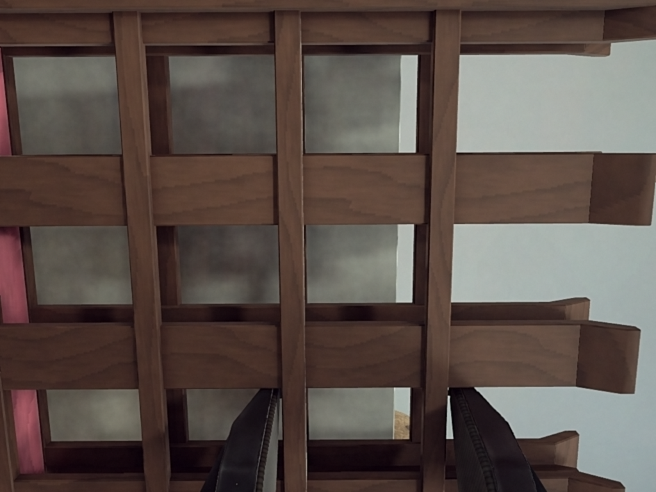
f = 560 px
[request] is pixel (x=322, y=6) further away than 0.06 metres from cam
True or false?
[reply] True
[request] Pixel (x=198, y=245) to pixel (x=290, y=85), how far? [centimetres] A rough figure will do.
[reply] 8 centimetres
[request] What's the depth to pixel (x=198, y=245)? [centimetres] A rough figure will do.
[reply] 17 centimetres
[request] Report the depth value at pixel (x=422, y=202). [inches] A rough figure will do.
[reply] 4 inches
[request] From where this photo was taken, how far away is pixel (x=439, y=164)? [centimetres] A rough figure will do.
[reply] 11 centimetres
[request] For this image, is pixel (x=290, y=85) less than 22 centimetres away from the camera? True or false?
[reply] True
